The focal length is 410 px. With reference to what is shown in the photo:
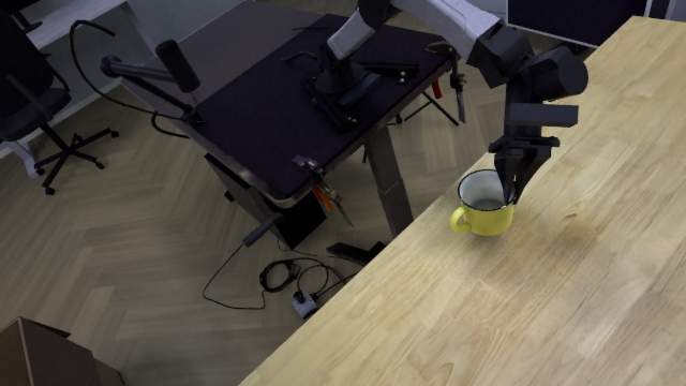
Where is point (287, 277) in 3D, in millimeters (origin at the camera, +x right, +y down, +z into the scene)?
(-234, 357, 1742)

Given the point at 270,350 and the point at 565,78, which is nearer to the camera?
the point at 565,78

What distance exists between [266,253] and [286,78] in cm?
89.6

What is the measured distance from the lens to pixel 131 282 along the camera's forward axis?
2.007 m

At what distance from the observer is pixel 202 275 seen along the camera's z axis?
190.4 cm

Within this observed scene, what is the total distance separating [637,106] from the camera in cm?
90.9

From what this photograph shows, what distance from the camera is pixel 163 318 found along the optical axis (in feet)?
5.891

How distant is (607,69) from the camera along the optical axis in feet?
3.339

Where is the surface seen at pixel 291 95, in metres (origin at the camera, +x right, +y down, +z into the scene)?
(-0.150, -0.280, 1.188)

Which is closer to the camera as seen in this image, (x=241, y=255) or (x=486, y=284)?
(x=486, y=284)

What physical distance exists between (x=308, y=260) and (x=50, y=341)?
942 millimetres

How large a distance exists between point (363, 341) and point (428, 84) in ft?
2.219

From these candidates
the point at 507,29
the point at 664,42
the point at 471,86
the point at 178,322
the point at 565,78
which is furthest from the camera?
the point at 471,86

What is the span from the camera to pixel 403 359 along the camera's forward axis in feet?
2.258

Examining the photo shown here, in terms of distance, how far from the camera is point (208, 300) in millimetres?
1791

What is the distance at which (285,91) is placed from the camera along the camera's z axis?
3.978ft

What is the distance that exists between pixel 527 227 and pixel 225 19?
1.560m
